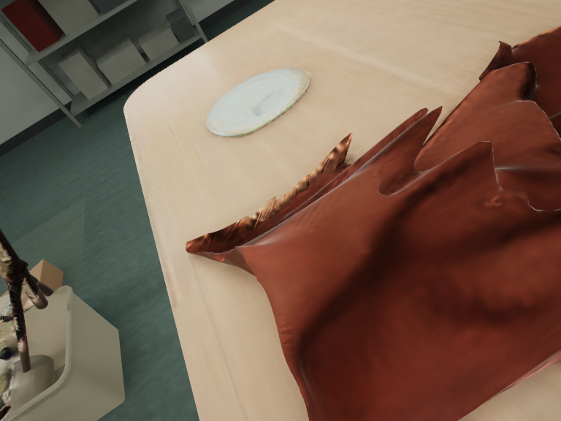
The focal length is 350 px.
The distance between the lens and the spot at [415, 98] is 195 mm.
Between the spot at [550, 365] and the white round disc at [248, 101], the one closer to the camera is the spot at [550, 365].
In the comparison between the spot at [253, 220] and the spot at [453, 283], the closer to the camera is the spot at [453, 283].
